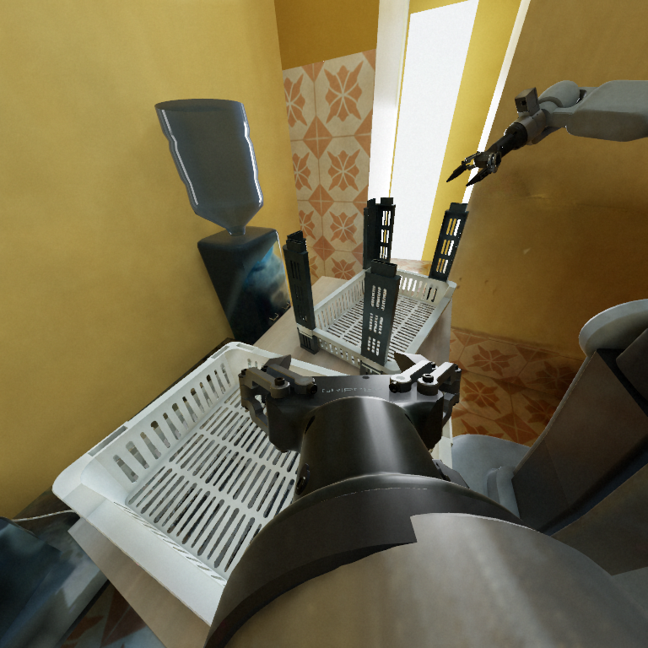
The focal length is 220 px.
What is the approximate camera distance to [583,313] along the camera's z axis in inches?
39.20

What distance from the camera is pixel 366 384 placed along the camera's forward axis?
0.13m

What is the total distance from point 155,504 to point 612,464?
0.67m

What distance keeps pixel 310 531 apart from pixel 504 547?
0.03 meters

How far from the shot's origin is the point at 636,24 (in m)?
0.59

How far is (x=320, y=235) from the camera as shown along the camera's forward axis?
156.4 cm

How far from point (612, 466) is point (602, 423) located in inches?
2.43

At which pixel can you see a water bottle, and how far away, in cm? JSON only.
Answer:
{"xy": [190, 132], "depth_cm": 64.2}

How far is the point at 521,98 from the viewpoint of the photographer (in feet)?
1.97

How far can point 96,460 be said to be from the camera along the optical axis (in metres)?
0.27

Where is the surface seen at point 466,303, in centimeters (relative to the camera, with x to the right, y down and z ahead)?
(76.4, -11.1, 120.2)

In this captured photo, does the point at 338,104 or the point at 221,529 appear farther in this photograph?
the point at 338,104

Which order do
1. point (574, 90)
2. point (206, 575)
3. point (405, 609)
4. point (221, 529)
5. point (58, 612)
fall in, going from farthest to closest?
point (574, 90) > point (58, 612) > point (221, 529) > point (206, 575) > point (405, 609)

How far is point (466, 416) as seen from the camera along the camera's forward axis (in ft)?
3.95

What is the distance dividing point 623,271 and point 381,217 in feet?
3.25

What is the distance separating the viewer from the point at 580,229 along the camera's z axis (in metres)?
0.85

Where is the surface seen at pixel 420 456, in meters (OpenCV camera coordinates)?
(0.027, 0.038, 0.063)

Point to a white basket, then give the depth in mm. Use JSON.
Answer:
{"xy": [94, 489], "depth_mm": 261}

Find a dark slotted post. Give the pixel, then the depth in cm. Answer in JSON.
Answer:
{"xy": [389, 281], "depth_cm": 33.8}

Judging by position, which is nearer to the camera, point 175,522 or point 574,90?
point 175,522
